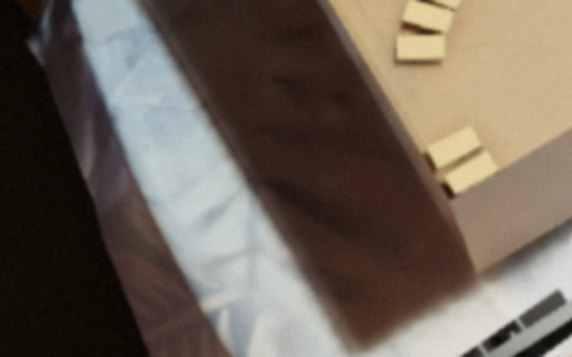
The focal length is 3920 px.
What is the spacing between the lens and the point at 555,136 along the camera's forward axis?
153.8cm

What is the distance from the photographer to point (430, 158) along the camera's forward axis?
60.76 inches

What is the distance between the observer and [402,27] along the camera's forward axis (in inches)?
61.28

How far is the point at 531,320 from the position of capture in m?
1.211

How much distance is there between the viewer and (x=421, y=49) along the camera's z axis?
60.92 inches

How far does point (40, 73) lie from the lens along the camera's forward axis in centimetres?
202.8
